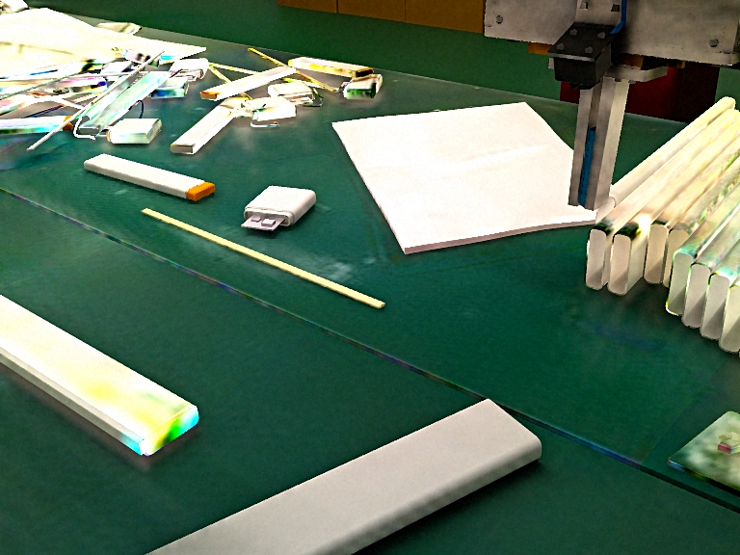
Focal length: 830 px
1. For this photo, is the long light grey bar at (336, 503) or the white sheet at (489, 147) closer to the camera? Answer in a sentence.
In the comparison between the long light grey bar at (336, 503) and the white sheet at (489, 147), the closer to the camera is the long light grey bar.
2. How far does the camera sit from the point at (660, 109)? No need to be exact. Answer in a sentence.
The distance between the lens and the point at (660, 109) is 88 cm.
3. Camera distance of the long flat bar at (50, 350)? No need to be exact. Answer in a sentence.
Along the camera's viewing axis, the long flat bar at (50, 350) is 46 cm out.
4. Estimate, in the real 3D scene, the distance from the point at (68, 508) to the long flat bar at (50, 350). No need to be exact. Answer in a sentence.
The point at (68, 508) and the long flat bar at (50, 350) are 12 cm apart.
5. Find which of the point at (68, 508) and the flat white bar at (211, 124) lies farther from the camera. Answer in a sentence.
For the point at (68, 508) versus the flat white bar at (211, 124), the deeper object is the flat white bar at (211, 124).
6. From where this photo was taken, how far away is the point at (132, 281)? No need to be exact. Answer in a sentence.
The z-distance from the camera to the point at (132, 281) is 55 cm.
